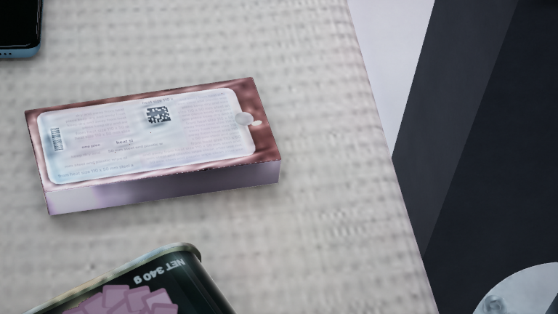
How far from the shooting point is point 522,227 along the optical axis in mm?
843

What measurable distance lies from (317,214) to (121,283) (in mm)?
130

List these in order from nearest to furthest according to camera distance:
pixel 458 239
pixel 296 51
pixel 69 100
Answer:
1. pixel 69 100
2. pixel 296 51
3. pixel 458 239

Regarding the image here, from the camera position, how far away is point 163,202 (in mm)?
462

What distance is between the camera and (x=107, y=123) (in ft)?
1.51

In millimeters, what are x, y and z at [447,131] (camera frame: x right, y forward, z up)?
(140, 780, 21)

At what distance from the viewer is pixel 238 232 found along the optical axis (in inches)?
17.88

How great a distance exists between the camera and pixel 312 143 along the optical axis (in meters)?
0.49

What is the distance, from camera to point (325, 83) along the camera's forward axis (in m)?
0.52

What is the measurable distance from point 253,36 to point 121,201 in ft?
0.46

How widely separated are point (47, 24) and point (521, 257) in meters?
0.53

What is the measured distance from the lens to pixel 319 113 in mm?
505

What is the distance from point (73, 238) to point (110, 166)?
1.53 inches

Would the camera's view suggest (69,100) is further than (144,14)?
No

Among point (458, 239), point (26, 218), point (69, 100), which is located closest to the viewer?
point (26, 218)

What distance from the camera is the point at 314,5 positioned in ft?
1.83

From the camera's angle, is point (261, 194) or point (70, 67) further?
point (70, 67)

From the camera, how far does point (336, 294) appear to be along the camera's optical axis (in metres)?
0.44

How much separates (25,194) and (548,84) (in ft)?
1.32

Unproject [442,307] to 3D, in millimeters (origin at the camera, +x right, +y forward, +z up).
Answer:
(166, 950, -153)

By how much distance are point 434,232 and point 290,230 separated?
40.1cm

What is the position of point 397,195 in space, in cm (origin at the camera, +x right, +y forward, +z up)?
(6.1, 47.6, -2.0)

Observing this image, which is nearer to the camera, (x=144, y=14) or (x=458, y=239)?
(x=144, y=14)
